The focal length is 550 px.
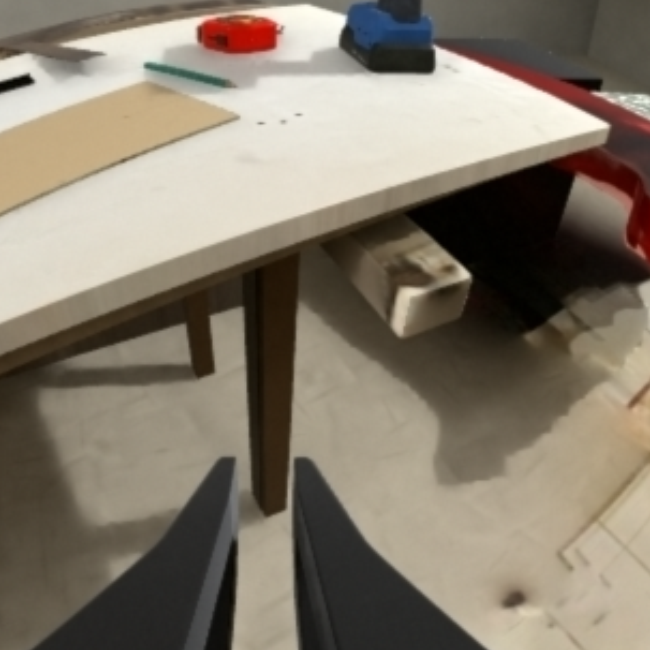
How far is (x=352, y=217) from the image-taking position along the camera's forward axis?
337mm

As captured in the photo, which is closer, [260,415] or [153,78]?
[153,78]

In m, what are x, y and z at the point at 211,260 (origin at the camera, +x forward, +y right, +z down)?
(0.290, -0.061, -0.035)

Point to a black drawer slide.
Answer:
[22,80]

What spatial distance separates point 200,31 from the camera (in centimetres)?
54.7

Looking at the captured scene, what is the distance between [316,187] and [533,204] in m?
1.474

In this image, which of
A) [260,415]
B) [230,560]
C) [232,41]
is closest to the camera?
[230,560]

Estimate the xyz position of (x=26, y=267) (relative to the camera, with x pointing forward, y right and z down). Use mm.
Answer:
(261, -157, -31)

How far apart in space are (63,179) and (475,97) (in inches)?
14.89

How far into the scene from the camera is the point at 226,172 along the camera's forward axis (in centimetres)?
34.1

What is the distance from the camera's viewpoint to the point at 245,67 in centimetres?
51.0

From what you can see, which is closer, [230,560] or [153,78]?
[230,560]

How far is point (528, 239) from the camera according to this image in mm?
1729

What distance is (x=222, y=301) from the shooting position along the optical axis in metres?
1.393

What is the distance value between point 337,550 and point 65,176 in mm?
337

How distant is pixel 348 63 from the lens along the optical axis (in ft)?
1.762

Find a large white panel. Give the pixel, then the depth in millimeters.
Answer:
[185,202], 312 millimeters

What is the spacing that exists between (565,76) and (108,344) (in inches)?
56.46

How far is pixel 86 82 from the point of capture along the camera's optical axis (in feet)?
1.563

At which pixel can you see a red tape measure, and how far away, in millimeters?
[224,33], 527 millimeters

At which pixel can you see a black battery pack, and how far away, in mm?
(387,54), 502 mm
